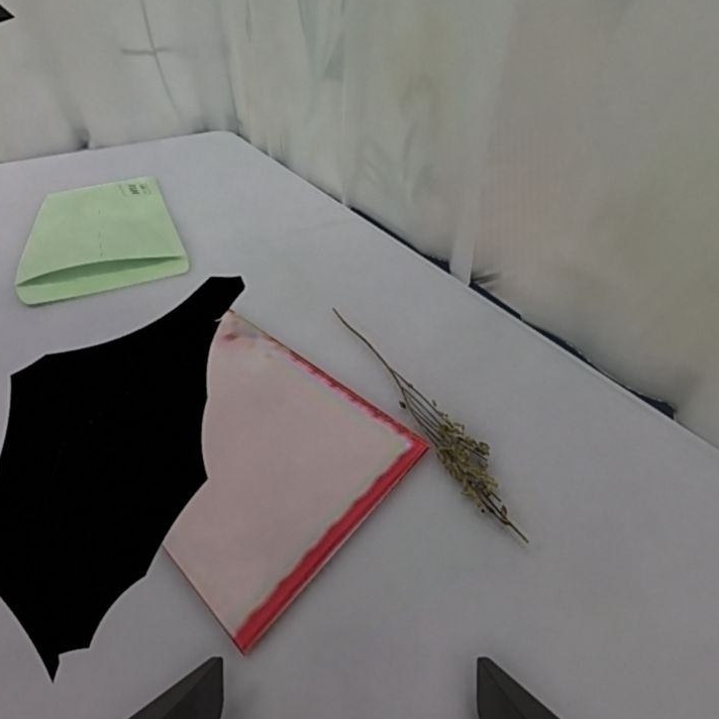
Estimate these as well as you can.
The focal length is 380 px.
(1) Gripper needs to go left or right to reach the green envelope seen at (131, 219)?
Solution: That's left.
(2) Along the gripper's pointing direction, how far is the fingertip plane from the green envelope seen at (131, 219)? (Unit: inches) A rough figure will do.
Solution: Roughly 10 in.
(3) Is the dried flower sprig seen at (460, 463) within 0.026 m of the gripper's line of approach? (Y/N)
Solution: N.
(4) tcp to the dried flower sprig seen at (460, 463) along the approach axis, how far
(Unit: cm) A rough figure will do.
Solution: Roughly 7 cm ahead of the tips.
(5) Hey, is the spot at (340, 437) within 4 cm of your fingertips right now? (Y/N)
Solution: N.
